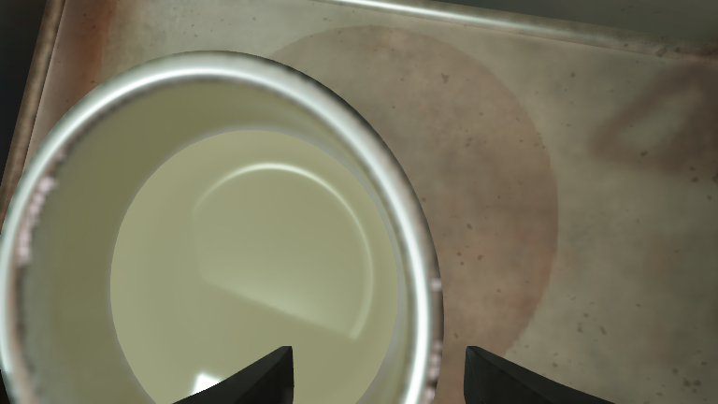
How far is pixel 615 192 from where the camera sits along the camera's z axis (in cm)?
23.6

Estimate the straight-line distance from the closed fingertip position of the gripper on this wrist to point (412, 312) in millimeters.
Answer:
69

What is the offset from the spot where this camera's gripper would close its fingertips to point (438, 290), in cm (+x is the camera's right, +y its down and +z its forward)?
(2.8, -0.6, 6.3)

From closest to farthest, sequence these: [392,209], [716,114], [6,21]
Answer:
[392,209]
[716,114]
[6,21]

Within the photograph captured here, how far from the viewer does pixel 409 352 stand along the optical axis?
17.0 cm

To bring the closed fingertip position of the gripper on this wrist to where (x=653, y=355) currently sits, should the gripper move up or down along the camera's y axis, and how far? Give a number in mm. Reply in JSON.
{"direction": "down", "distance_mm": 45}

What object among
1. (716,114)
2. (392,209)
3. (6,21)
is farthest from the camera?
(6,21)

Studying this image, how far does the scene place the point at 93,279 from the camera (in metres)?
0.267

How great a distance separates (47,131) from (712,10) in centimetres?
47.1

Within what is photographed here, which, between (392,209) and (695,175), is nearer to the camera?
(392,209)

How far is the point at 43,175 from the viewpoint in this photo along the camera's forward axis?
224mm

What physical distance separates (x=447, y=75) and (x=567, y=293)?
6.18 inches

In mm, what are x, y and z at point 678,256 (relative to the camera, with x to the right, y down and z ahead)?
(183, 31, 226)

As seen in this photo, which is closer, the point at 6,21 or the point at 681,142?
the point at 681,142

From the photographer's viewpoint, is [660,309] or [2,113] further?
[2,113]

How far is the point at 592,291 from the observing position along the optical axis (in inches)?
9.33

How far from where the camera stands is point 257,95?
204mm

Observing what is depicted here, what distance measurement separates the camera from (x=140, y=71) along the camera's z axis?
0.677 ft

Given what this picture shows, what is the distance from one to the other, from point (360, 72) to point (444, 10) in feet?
0.222

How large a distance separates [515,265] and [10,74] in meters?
0.422

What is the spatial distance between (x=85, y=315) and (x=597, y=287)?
0.325 metres

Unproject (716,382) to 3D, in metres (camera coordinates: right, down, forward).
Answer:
(0.198, 0.100, 0.219)

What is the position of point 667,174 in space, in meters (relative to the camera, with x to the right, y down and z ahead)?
(0.179, -0.016, 0.229)

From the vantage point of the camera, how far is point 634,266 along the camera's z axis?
9.12 inches

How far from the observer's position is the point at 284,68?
18.7 centimetres

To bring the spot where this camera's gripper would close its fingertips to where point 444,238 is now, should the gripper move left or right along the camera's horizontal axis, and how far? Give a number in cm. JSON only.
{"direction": "right", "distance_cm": 5.2}

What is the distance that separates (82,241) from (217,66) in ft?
0.516
